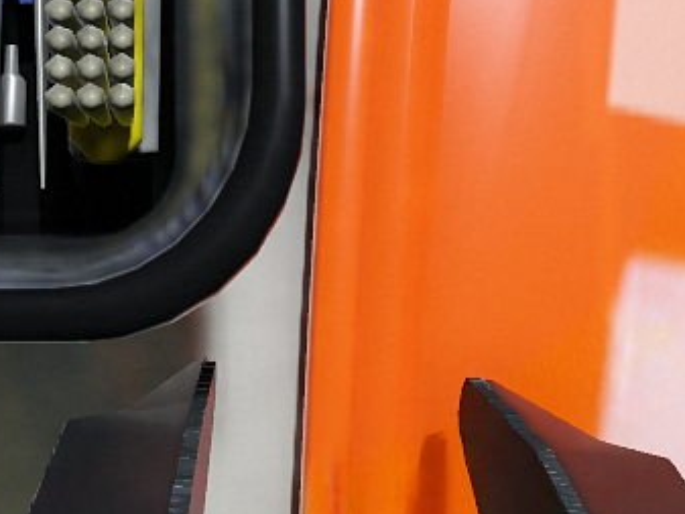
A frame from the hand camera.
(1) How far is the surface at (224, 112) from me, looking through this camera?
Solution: ~9.9cm.
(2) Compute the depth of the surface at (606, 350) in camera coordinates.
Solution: ~15.2cm.
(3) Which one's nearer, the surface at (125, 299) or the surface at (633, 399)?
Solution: The surface at (125, 299).
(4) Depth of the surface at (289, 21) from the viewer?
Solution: ~9.0cm.
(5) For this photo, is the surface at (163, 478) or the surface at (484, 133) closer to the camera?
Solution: The surface at (163, 478).
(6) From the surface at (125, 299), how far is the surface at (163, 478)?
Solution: ~1.6cm.
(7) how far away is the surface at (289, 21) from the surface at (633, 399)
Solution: ~8.8cm.
